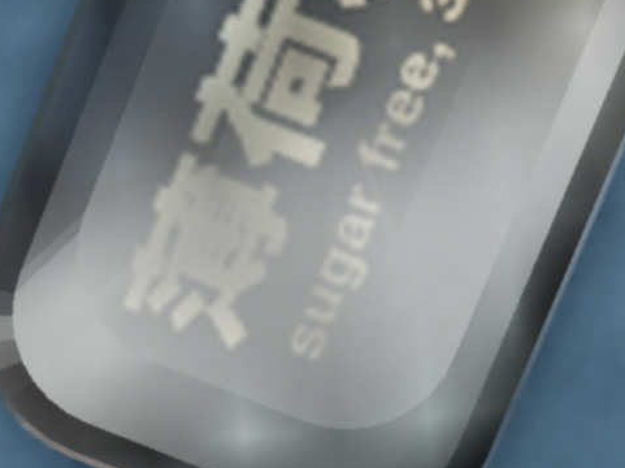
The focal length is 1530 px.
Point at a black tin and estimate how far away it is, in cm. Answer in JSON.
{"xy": [269, 182], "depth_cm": 13.0}
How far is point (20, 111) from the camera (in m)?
0.156
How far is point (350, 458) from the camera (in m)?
0.132
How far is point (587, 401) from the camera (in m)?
0.157
